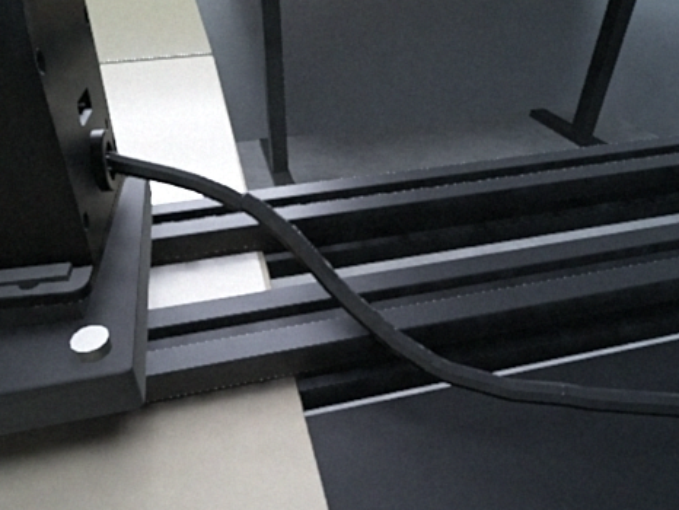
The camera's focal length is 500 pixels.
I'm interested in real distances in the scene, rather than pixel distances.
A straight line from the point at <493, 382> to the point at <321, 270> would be 5.7 cm long.
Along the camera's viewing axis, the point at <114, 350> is 12.3 cm out.
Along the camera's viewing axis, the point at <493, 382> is 14.1 cm out.
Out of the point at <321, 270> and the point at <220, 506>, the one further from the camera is the point at <321, 270>.
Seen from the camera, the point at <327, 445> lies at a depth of 14.6 cm.
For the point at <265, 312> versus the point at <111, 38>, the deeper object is the point at <111, 38>.
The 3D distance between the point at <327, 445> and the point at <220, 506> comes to 3.6 cm.
